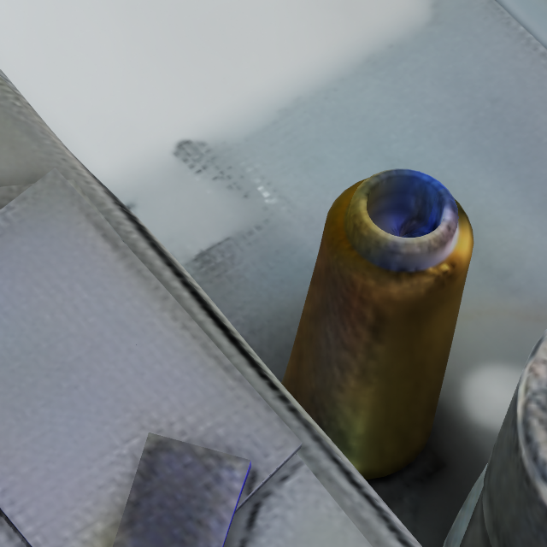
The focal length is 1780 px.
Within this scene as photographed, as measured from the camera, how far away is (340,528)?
0.30m

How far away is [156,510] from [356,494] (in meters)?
0.04

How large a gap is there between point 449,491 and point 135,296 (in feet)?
0.80

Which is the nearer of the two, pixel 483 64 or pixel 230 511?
pixel 230 511

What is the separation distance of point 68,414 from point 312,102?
0.33 m

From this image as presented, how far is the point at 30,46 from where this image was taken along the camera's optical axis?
2.066 feet

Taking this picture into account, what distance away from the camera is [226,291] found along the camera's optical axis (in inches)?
22.78

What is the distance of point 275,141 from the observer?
0.61m

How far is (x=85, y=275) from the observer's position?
0.32m

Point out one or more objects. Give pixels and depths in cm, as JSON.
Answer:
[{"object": "yellow thread cone", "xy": [380, 320], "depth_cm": 47.5}]

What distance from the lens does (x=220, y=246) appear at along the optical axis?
1.930 feet

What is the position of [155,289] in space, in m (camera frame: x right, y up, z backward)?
(-0.021, -0.003, -0.322)

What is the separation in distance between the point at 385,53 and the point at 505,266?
98mm

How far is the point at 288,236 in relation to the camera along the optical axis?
1.944 ft

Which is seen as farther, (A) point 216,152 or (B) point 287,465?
(A) point 216,152

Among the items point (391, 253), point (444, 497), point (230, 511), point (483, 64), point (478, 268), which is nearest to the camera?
point (230, 511)

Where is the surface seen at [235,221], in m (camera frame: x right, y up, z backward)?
(-0.013, 0.017, -0.594)

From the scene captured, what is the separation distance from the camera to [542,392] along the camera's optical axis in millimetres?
336
